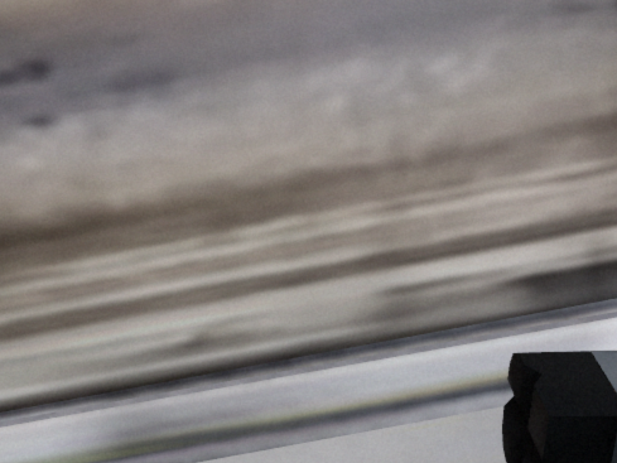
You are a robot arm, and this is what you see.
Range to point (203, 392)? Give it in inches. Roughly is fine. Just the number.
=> 10
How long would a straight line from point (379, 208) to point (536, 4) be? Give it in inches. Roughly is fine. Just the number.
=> 3
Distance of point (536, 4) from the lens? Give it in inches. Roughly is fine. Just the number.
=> 9
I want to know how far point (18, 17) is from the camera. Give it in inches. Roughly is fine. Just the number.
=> 9
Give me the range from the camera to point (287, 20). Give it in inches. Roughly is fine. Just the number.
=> 9
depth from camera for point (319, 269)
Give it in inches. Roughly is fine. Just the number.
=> 10
